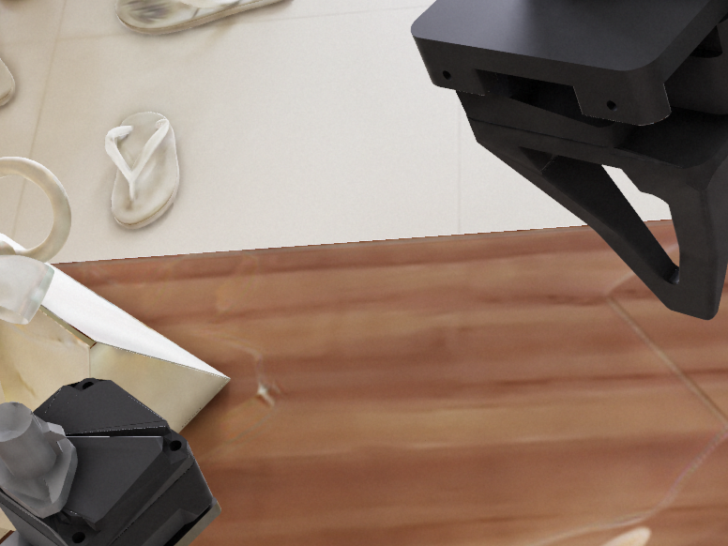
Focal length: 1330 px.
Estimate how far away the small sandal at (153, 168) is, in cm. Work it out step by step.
True size ≈ 8.3 cm
Edge pixels: (116, 172), (178, 166)
Apparent size = √((178 − 116)² + (172 − 166)²) = 62 px
Distance = focal length × true size ÷ apparent size = 1330 × 8.3 ÷ 62 = 178.0 cm
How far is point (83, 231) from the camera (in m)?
1.735
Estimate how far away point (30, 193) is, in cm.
177.9
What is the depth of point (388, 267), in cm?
51.8
